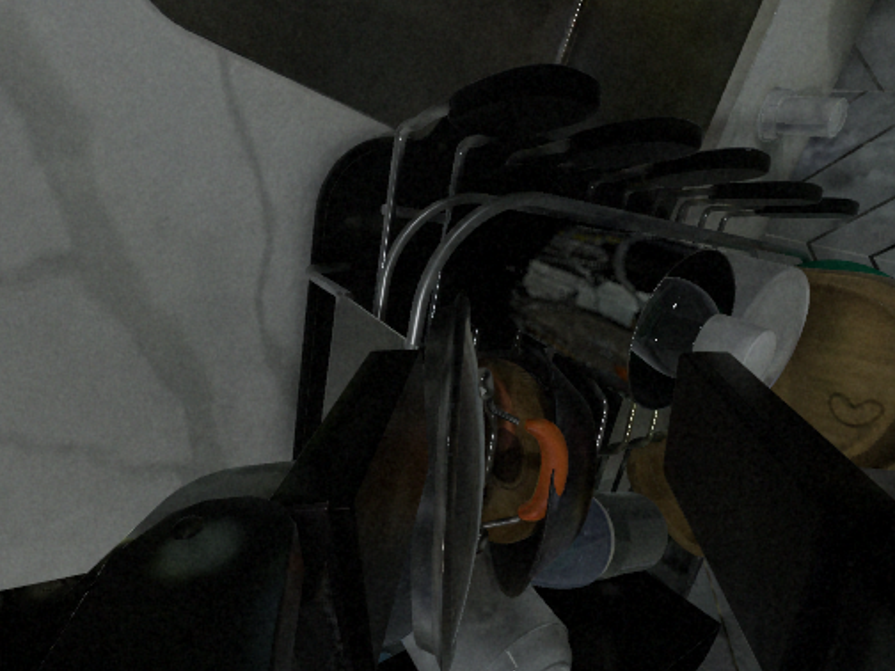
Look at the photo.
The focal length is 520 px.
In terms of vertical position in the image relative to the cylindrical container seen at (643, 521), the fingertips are further up.
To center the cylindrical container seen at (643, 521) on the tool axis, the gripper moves 0.100 m right and 0.214 m down.
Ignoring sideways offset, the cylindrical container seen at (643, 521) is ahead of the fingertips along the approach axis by 0.237 m.
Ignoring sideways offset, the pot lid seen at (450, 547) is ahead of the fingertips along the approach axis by 0.045 m.
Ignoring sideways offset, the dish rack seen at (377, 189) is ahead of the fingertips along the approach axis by 0.209 m.
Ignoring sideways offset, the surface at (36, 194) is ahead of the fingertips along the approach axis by 0.131 m.
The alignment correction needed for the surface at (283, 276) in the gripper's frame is 0.116 m left and 0.019 m down.
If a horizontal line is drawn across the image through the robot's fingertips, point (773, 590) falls below it.
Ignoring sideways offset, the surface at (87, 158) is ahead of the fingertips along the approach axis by 0.142 m.
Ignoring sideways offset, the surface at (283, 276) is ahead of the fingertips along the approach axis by 0.186 m.
